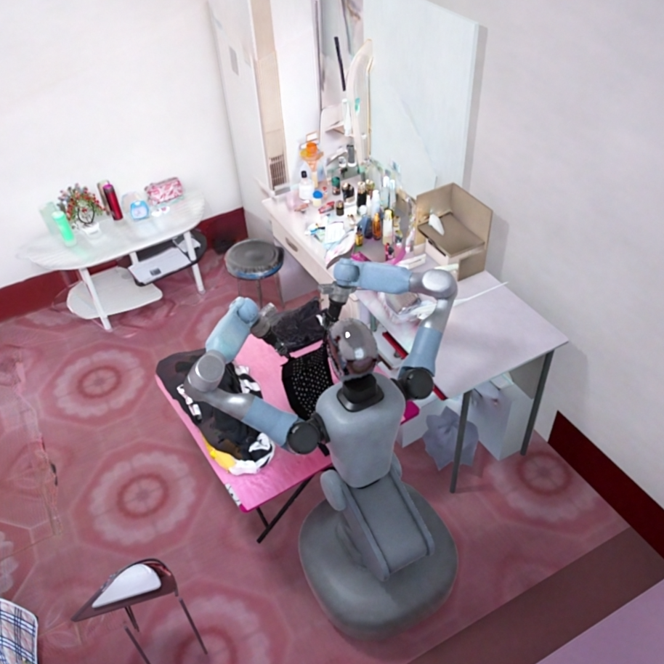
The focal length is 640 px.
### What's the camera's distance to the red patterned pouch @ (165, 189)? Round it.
Roughly 3.8 m

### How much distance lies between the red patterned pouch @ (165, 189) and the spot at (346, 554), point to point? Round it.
Roughly 2.4 m

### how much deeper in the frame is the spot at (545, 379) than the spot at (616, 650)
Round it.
Roughly 0.8 m

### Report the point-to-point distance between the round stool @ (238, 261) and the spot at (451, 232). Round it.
Roughly 1.3 m

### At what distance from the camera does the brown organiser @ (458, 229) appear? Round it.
Roughly 2.8 m

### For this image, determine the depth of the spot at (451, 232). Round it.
Roughly 2.7 m

